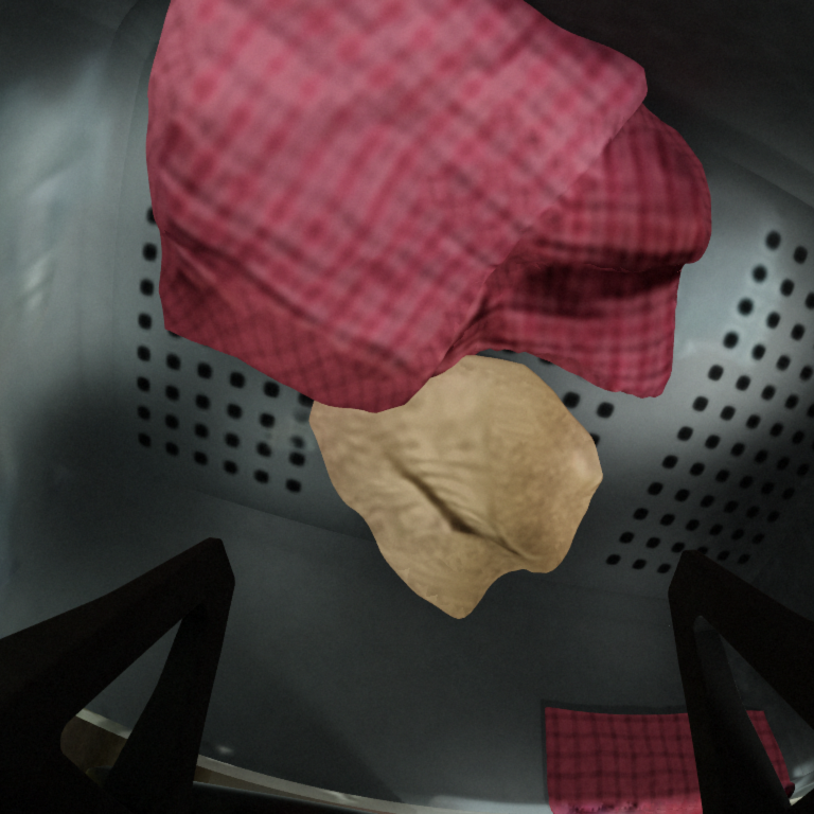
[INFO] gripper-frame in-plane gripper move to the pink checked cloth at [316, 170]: left by 27 mm, up by 78 mm
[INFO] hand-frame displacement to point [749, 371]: right by 101 mm, up by 16 mm, forward by 72 mm
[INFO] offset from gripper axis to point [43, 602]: left by 141 mm, down by 40 mm
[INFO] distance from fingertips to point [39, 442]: 148 mm
